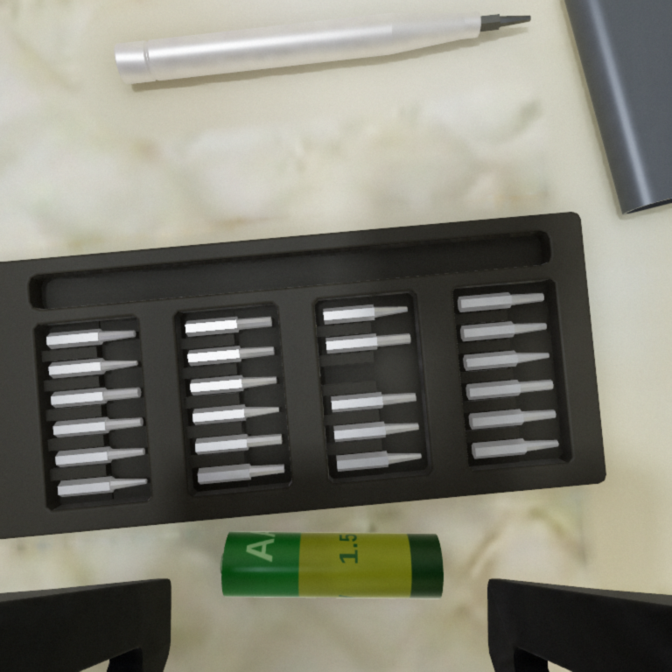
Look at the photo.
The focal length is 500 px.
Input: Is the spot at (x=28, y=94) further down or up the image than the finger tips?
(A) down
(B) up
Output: B
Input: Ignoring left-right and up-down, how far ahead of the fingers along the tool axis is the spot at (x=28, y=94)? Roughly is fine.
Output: 0.02 meters
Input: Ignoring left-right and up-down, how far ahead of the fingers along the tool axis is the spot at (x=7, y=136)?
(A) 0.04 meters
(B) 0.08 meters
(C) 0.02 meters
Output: C
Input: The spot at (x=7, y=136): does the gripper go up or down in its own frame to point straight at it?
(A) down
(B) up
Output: B
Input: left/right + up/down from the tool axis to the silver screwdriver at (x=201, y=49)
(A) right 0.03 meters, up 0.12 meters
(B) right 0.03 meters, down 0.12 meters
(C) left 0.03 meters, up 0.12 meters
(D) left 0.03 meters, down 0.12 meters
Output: C
